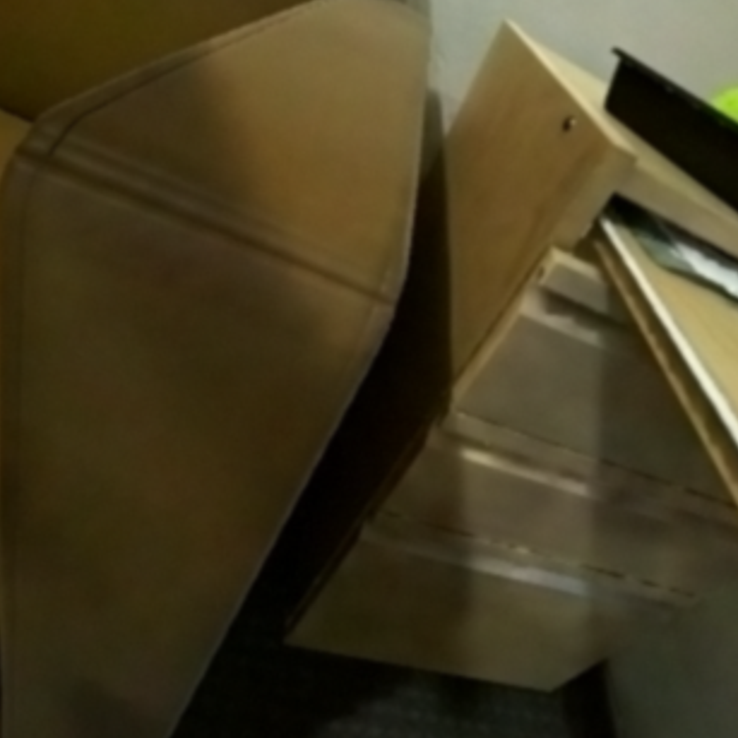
Seen from the camera, of point x=719, y=479 and the drawer at x=568, y=606 the further one is the drawer at x=568, y=606.
The image puts point x=162, y=3 at a depth of 21.7 inches.
Measured from the camera, point x=590, y=356 is 13.2 inches away.
Point x=164, y=229 has a depth from the camera of 5.5 inches.
